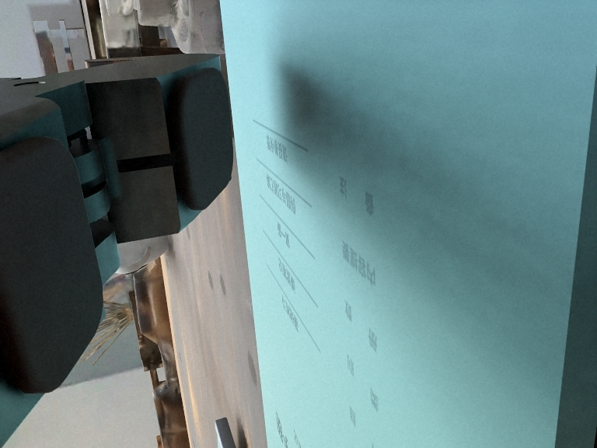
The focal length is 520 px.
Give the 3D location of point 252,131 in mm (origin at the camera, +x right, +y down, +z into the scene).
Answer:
(-18, -35, 200)

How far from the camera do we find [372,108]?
90 mm

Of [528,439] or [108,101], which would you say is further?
[108,101]

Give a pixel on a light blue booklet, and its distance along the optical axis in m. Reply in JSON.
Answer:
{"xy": [223, 425], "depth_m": 0.441}

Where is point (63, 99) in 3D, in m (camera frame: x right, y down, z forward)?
(-0.037, -0.020, 0.084)

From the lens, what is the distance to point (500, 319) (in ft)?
0.208

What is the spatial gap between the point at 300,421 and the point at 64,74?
0.474ft

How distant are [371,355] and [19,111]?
78mm

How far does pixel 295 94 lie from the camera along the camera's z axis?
0.135m

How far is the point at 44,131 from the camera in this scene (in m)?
0.068

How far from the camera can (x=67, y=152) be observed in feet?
0.227

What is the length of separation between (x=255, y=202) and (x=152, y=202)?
110mm

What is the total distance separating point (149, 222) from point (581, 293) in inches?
3.30

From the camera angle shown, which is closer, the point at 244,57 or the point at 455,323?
the point at 455,323

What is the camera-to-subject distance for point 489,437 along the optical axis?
0.070m

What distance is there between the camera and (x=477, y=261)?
66 millimetres

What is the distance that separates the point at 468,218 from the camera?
0.067 m

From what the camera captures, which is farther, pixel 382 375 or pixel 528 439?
pixel 382 375
